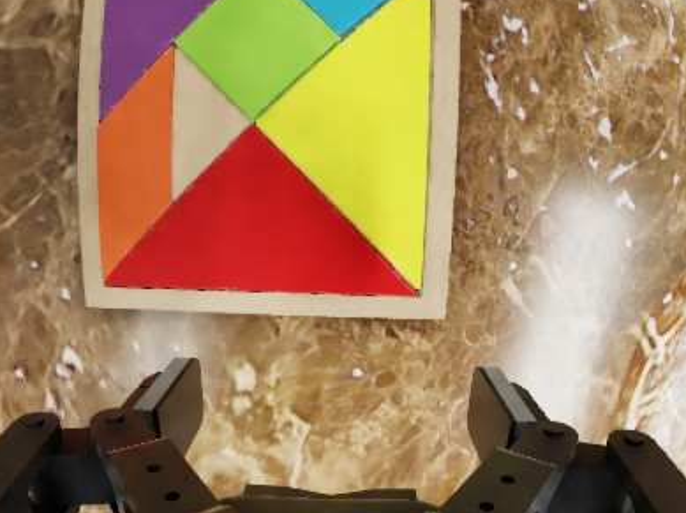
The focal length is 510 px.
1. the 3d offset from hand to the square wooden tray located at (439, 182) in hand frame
Right by 4.0cm, up by 5.9cm, forward by 6.1cm
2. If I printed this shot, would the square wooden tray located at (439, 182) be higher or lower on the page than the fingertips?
Higher
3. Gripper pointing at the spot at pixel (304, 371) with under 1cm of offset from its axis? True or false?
False
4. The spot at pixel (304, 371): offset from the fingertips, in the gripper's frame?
Left by 1.6cm, down by 2.6cm, forward by 7.4cm
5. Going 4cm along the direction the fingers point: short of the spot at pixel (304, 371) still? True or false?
True
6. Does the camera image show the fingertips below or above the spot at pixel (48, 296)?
Below
